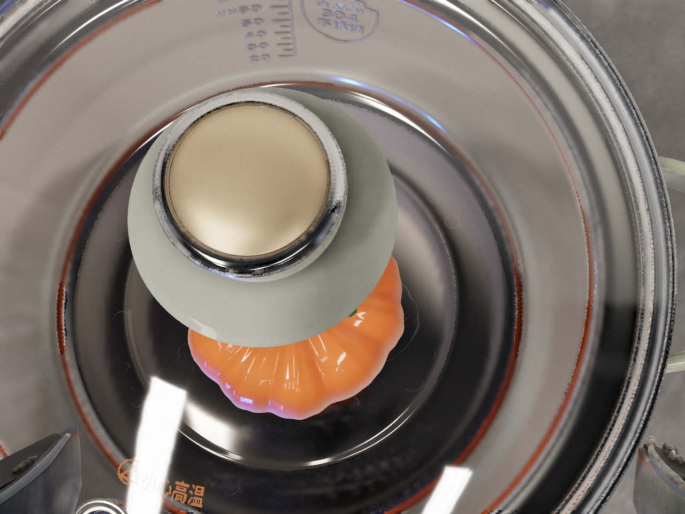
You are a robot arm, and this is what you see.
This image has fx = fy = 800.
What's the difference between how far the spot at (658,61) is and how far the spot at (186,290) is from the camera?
196 mm
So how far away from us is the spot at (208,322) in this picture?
204 mm
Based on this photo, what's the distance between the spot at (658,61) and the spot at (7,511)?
383 mm
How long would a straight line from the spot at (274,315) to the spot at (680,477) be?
113 mm
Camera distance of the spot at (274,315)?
203 mm
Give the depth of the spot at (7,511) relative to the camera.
102 mm
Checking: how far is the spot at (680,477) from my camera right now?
112 mm
